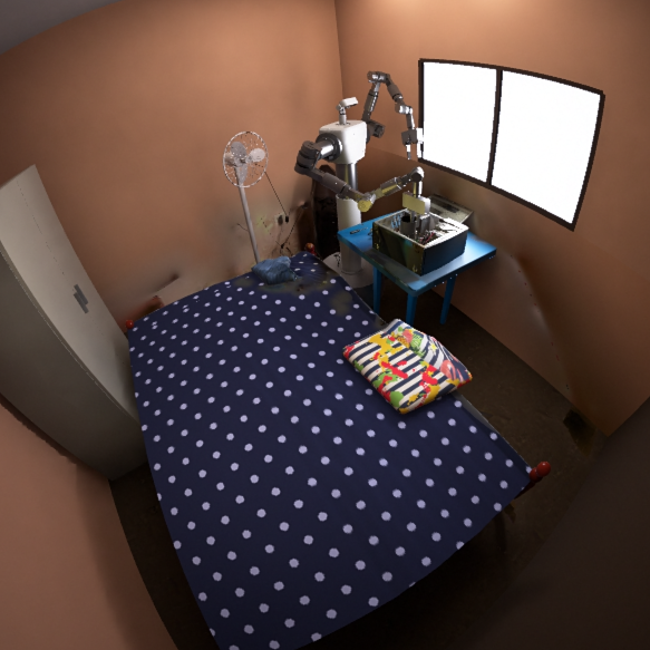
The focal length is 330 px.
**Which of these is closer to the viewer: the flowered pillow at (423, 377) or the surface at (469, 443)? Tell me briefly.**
Pretty sure it's the surface at (469, 443).

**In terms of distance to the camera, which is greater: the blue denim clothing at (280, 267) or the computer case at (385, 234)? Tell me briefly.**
The farther one is the blue denim clothing.

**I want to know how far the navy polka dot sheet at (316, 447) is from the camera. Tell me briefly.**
Somewhere near 1.23 meters.

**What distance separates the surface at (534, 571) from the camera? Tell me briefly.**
0.98 meters, roughly.

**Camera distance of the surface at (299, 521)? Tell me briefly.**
About 1.02 meters from the camera.

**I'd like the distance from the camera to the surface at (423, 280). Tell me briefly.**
Around 1.64 meters.

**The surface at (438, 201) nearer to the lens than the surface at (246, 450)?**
No

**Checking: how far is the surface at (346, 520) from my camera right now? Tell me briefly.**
Its depth is about 1.01 meters.

